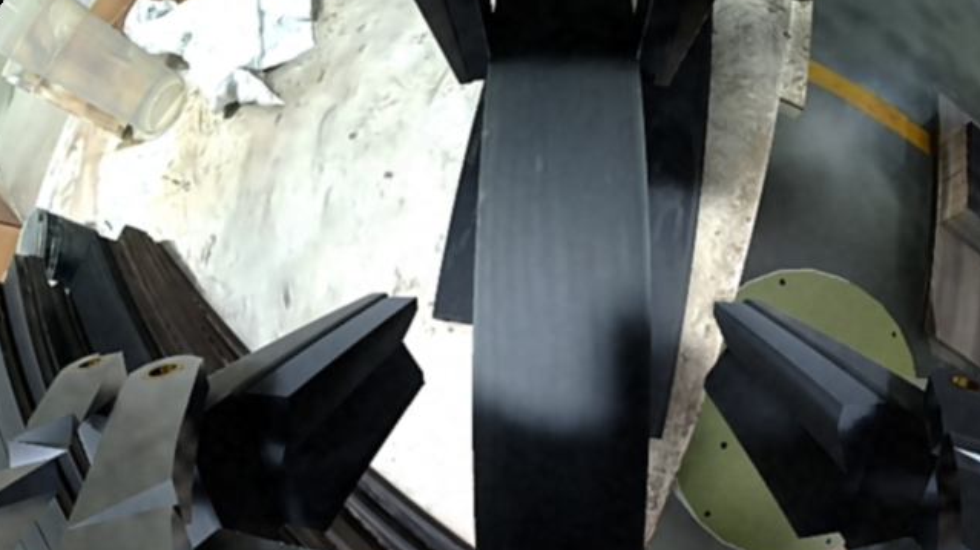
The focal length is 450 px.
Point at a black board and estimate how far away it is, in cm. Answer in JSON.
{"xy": [586, 376], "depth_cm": 11.9}
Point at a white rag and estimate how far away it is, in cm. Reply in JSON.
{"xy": [215, 32], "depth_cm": 24.2}
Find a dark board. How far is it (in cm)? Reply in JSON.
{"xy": [157, 331], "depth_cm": 20.0}
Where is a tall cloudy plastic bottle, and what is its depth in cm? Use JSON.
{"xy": [144, 89], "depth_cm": 22.8}
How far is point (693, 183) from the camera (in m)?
0.26
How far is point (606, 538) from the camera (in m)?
0.12
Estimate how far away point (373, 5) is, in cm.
28.2
